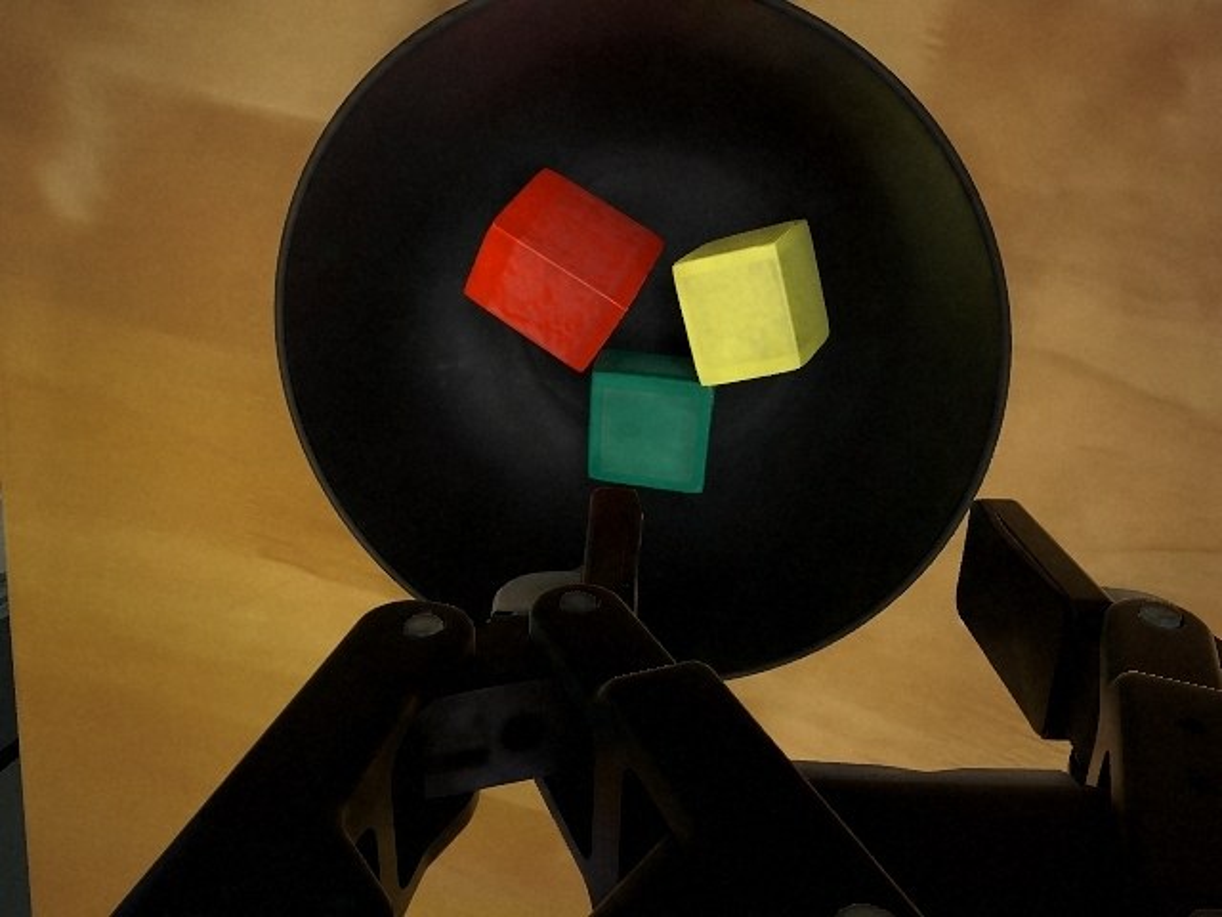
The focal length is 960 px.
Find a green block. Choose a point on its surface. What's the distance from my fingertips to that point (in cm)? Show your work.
Where the fingertips would meet: pixel (794, 534), depth ~ 16.8 cm
Green block: pixel (638, 434), depth ~ 26.9 cm
Forward = object depth - fingertip depth = 26.9 - 16.8 = 10.1 cm
Right of the fingertips ~ -2.4 cm
Down from the fingertips ~ -2.0 cm
Total distance = sqrt(forward**2 + right**2 + down**2) = sqrt(10.1**2 + (-2.4)**2 + (-2.0)**2) = 10.6 cm
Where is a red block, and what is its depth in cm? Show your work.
Pixel: (581, 281)
Edges: (494, 221), (626, 309)
Size in the image = sqrt((626 - 494)**2 + (309 - 221)**2) = 159 px
True size ~ 3.9 cm
Distance = focal length * true size / size in the image = 960 * 3.9 / 159 = 23.5 cm
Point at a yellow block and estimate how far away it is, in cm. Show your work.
Pixel: (730, 323)
Edges: (736, 235), (771, 374)
Size in the image = sqrt((771 - 736)**2 + (374 - 235)**2) = 143 px
True size ~ 3.9 cm
Distance = focal length * true size / size in the image = 960 * 3.9 / 143 = 26.2 cm
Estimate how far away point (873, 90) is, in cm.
20.2
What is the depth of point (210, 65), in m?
0.28
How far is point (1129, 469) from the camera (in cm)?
27.6
